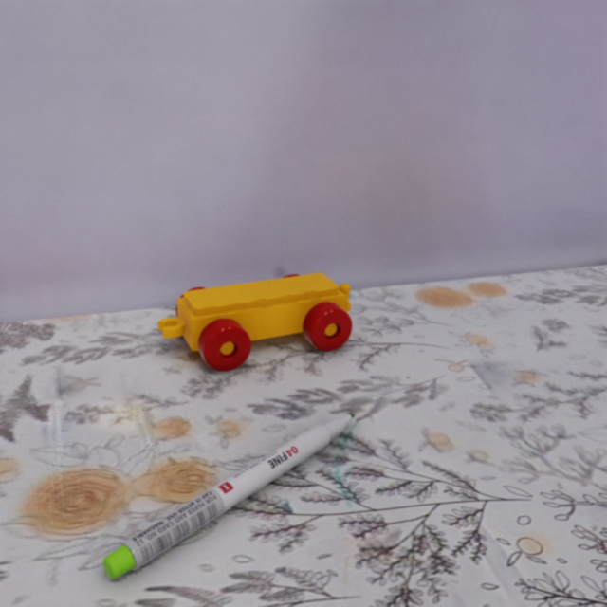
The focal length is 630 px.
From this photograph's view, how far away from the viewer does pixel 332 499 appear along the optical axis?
0.849 feet

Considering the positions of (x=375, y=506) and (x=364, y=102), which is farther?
(x=364, y=102)

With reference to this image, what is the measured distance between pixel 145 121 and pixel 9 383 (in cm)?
18.7

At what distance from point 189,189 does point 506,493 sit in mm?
287

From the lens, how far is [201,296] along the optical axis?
0.361 metres

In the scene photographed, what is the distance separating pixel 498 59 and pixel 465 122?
0.050 meters

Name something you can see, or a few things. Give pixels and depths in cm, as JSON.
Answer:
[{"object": "white pen", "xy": [115, 566], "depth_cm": 21.3}, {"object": "yellow toy car", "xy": [227, 324], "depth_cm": 34.1}]

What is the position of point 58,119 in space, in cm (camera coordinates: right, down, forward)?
(-15.4, -11.5, 39.7)

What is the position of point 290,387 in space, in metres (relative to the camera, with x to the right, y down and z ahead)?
(-0.007, 0.045, 0.337)

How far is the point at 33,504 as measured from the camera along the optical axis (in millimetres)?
251

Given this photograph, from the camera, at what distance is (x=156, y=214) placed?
1.439 ft

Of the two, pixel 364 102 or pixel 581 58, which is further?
pixel 581 58

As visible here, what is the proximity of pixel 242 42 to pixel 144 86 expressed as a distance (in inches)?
2.75

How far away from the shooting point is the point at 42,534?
0.775ft

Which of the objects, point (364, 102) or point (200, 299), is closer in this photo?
point (200, 299)

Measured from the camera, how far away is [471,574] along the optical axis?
226 mm

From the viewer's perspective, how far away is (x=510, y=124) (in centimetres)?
49.4

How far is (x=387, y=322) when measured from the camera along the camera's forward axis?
1.361ft
